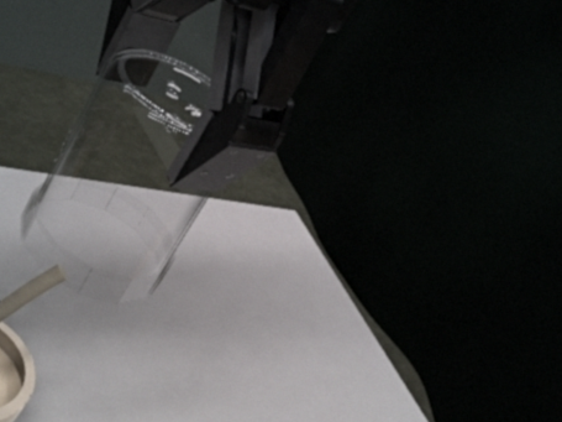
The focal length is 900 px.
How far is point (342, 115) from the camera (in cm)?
224.2
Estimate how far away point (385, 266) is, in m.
2.017
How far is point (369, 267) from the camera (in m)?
2.056
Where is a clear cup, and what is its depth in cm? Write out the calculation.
Location: (131, 224)
Edges: (68, 288), (192, 67)
Apparent size = sqrt((192 - 68)**2 + (288 - 67)**2) = 253 px
Real size ~ 11.7 cm
Depth = focal length * real size / apparent size = 900 * 11.7 / 253 = 41.6 cm
